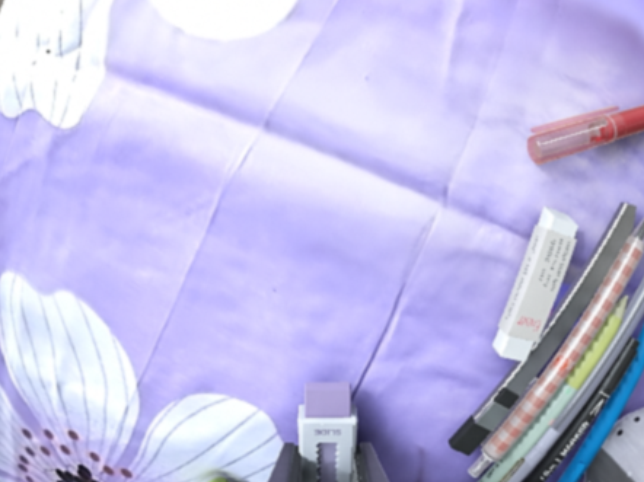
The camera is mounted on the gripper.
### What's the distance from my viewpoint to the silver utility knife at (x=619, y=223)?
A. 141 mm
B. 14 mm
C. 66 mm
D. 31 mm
A

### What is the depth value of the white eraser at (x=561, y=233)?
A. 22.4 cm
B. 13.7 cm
B

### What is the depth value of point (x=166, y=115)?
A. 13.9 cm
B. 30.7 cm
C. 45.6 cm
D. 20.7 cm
A

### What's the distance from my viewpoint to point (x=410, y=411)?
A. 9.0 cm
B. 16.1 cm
B

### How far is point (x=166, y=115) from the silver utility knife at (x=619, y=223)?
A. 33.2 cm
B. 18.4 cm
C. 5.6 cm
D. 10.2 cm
B

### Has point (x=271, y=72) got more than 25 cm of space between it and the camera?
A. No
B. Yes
A

